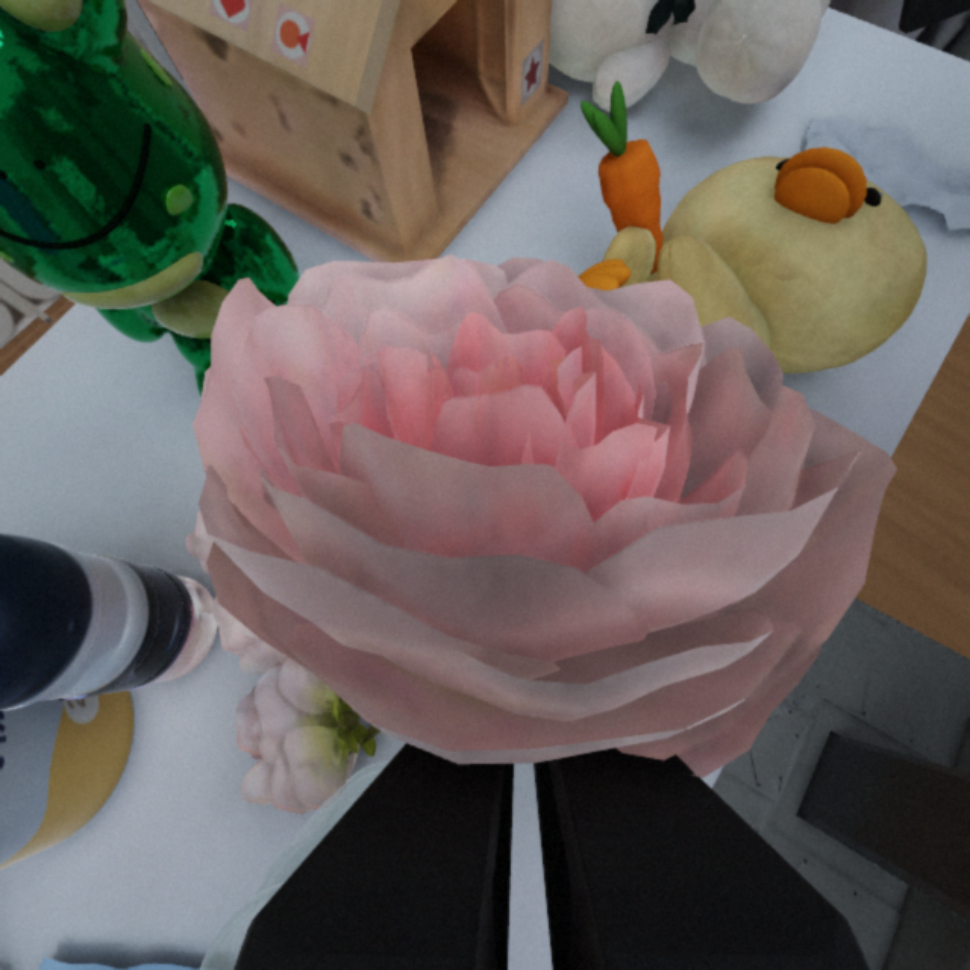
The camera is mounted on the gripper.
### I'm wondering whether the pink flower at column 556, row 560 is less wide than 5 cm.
No.

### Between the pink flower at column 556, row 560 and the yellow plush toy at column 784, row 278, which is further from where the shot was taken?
yellow plush toy

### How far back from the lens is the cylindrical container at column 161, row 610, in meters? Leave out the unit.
0.294

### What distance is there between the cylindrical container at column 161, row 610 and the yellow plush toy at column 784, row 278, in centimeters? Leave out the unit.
40.0

